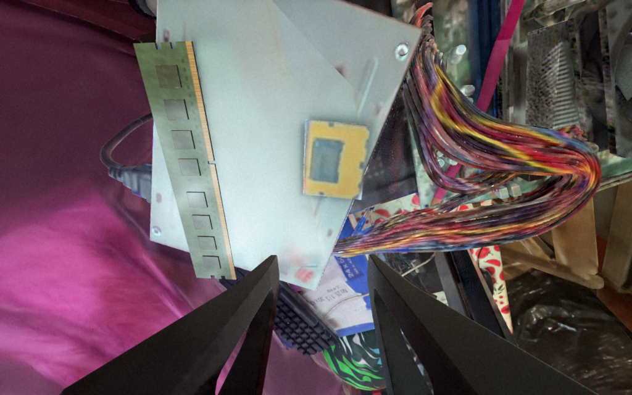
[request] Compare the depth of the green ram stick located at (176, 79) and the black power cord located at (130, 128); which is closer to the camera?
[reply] The green ram stick
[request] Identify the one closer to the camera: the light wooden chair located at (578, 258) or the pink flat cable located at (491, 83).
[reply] The pink flat cable
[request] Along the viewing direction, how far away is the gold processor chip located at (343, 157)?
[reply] 11.7 cm
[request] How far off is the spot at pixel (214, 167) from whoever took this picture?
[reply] 12.7 cm
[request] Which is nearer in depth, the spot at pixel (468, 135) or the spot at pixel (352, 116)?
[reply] The spot at pixel (468, 135)
